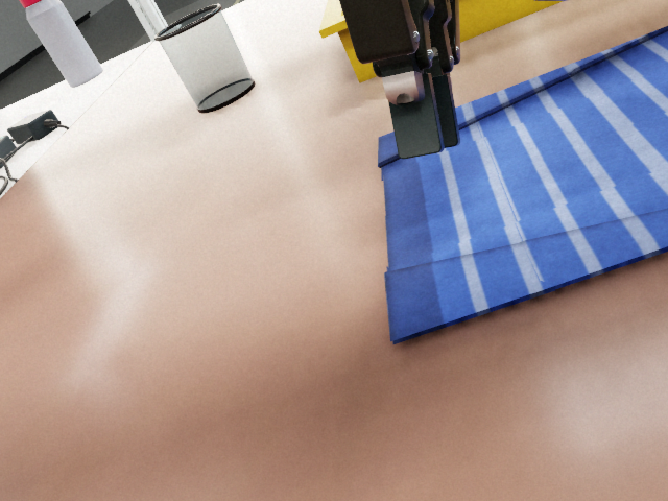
Q: How far into the scene is the black pen holder located at (201, 31), counting from the camera? In cm, please. A rough figure will do. Don't use digits.
A: Eighty-two centimetres.
Q: Depth of the power brick located at (23, 130) from the viewer? In cm, please. A rough figure will do. Don't use digits.
A: One hundred twenty-one centimetres.
Q: The grey flask located at (77, 72) and point (433, 405): which is further from the camera?
A: The grey flask located at (77, 72).
Q: how far past point (315, 67) is point (48, 122), depth-wise
In cm, please. A rough figure will do. Don't use digits.
A: Thirty-five centimetres.
Q: I'm wondering how far the power brick located at (23, 130) is from the grey flask located at (77, 72). In cm, please. A rough figure will do. Don't use digits.
A: Thirty-five centimetres.
